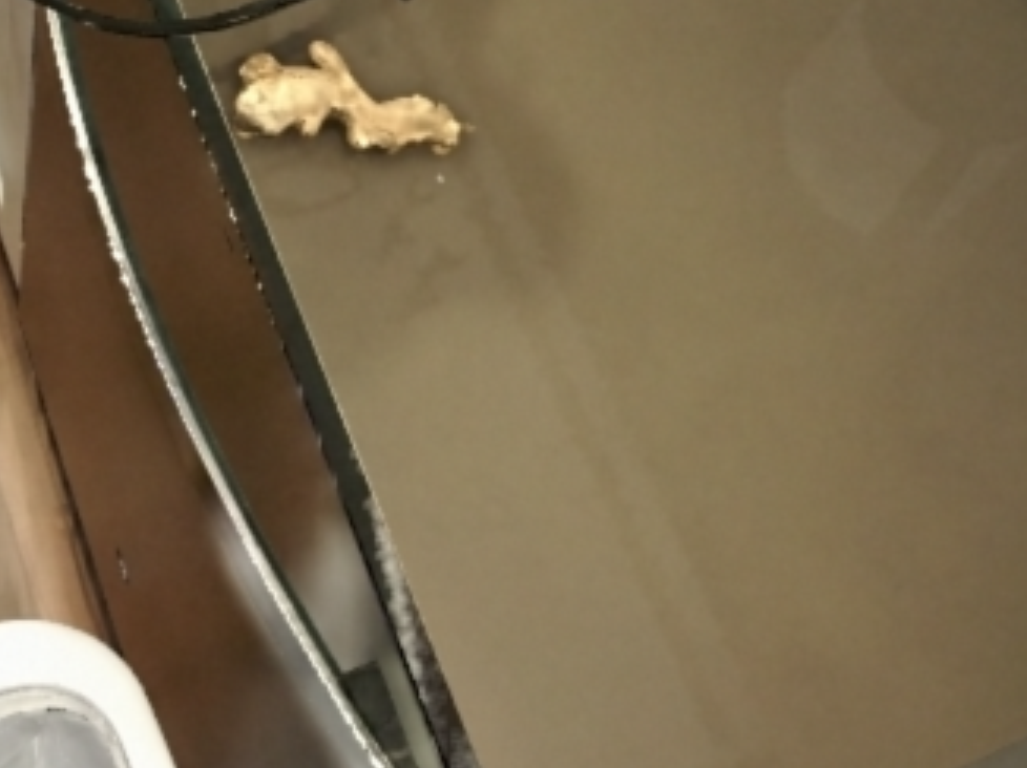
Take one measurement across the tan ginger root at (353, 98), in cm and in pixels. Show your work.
True span ≈ 9.6 cm
Edge pixels: (243, 84), (449, 111)
Span in pixels = √((449 - 243)² + (111 - 84)²) = 208 px
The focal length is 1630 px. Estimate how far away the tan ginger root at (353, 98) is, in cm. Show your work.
Distance from the camera = focal length · true span / span in pixels = 1630 · 9.6 / 208 = 75.2 cm
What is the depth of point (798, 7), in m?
0.86
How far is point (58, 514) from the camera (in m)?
1.56
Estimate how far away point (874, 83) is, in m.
0.84
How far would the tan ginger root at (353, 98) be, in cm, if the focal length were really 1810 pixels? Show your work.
Distance from the camera = focal length · true span / span in pixels = 1810 · 9.6 / 208 = 83.5 cm
